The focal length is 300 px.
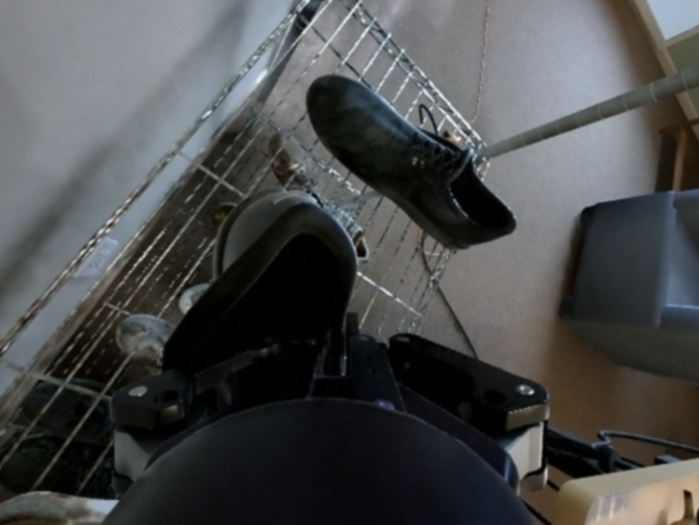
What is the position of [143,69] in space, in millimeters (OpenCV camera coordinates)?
(-194, -185, 267)

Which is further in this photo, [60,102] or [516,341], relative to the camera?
[516,341]

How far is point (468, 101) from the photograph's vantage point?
1.392 metres

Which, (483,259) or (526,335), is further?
(526,335)

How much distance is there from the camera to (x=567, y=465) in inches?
38.16

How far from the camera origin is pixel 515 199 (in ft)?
5.106

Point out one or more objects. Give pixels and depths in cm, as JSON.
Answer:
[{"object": "black shoe", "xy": [396, 163], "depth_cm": 35.5}]

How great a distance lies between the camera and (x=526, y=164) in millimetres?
1614

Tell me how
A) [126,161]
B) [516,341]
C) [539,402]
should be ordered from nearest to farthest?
[539,402], [126,161], [516,341]

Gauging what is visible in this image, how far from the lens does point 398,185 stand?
0.384m

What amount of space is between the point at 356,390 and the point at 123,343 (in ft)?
2.207

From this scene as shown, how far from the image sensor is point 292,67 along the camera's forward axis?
3.159ft

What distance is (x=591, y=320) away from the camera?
1.548 meters

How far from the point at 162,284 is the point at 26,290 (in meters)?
0.454

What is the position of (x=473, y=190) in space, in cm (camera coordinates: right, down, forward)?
(17.6, -10.6, 42.1)

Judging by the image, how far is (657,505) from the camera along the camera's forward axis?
325 millimetres

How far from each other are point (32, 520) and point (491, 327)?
1508mm

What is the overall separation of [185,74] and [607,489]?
24.72 inches
